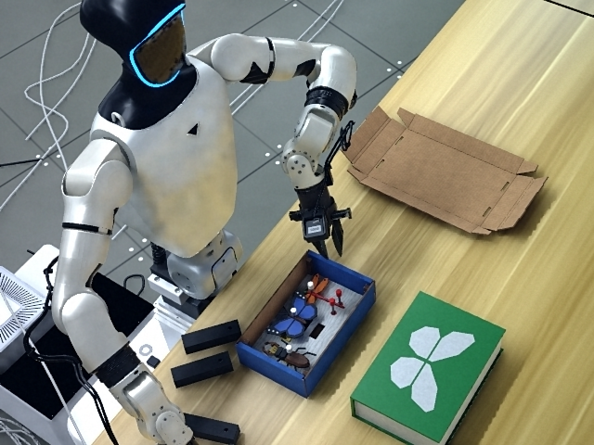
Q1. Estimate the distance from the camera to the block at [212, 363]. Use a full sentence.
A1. By my estimate, the block at [212, 363] is 165 cm from the camera.

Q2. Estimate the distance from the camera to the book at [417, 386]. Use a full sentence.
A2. By my estimate, the book at [417, 386] is 155 cm from the camera.

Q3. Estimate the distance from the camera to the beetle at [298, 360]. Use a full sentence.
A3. By my estimate, the beetle at [298, 360] is 163 cm from the camera.

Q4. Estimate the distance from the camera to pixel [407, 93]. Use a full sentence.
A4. By my estimate, pixel [407, 93] is 202 cm from the camera.

